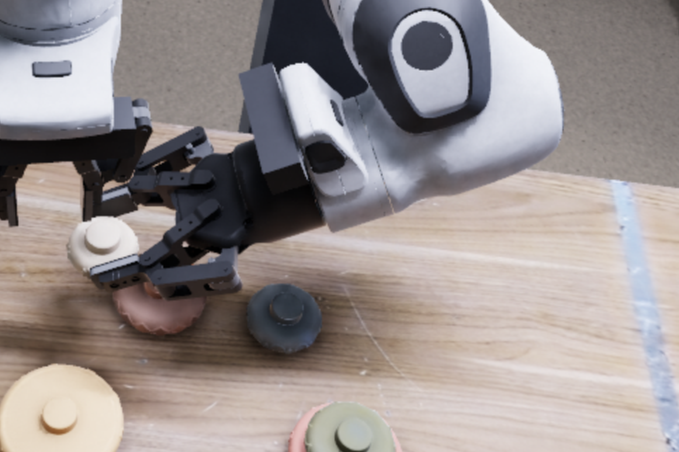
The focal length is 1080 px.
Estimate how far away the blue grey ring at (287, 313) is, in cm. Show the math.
True size ≈ 6.1 cm
Edges: (257, 291), (310, 344)
Size in the image = sqrt((310 - 257)^2 + (344 - 291)^2) = 75 px
Depth = focal length * true size / size in the image = 1080 * 6.1 / 75 = 87.8 cm
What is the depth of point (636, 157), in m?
2.253
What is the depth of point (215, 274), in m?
0.732
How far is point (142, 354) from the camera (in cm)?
85.1
